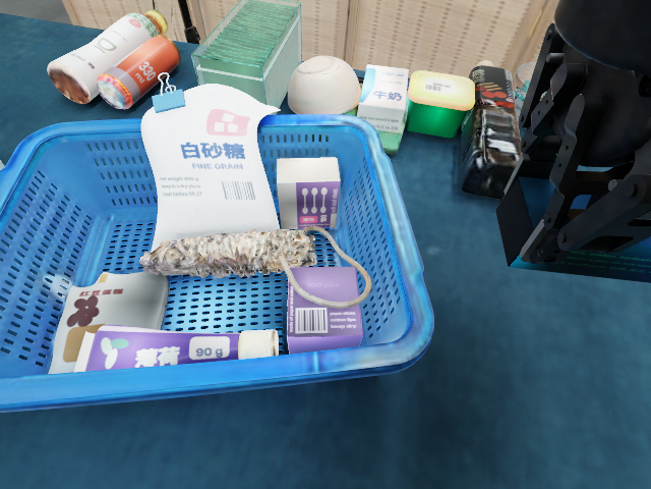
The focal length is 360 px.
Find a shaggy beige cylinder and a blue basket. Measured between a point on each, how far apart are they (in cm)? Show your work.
Shaggy beige cylinder: at (195, 254), depth ≈ 34.6 cm
Blue basket: at (61, 152), depth ≈ 36.2 cm
Offset in the image plane ≈ 17.5 cm
Depth offset = 36.2 − 34.6 = 1.6 cm
Distance = √(offset in the image plane² + depth offset²) = √(17.5² + 1.6²) = 17.6 cm
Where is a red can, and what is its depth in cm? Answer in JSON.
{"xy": [116, 91], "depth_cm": 51.3}
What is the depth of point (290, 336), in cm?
29.8
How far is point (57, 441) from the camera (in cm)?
29.0
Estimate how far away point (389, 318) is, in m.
0.298
